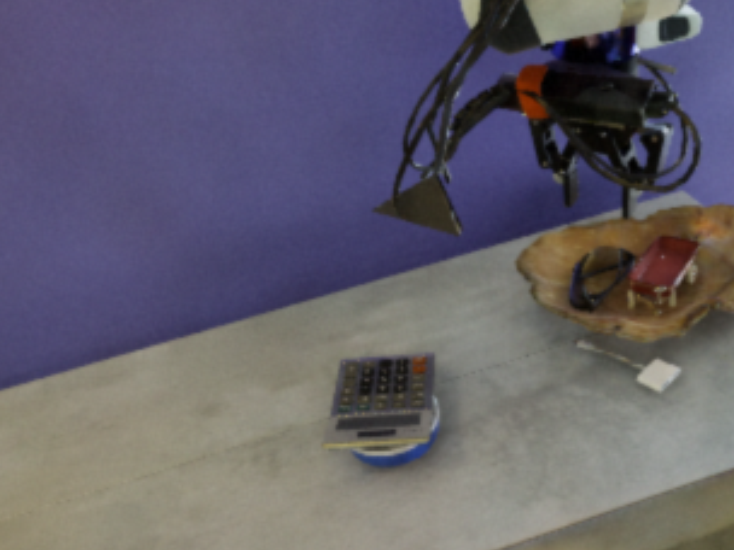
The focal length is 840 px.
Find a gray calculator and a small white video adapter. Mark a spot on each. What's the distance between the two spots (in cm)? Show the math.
Gray calculator: pixel (397, 387), depth ≈ 83.9 cm
Small white video adapter: pixel (667, 375), depth ≈ 84.7 cm
Offset in the image plane ≈ 27.2 cm
Depth offset = 84.7 − 83.9 = 0.8 cm
Straight-line distance = √(offset in the image plane² + depth offset²) = √(27.2² + 0.8²) = 27.2 cm
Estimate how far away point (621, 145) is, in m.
0.816
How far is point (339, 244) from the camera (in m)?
1.075
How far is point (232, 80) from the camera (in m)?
0.926
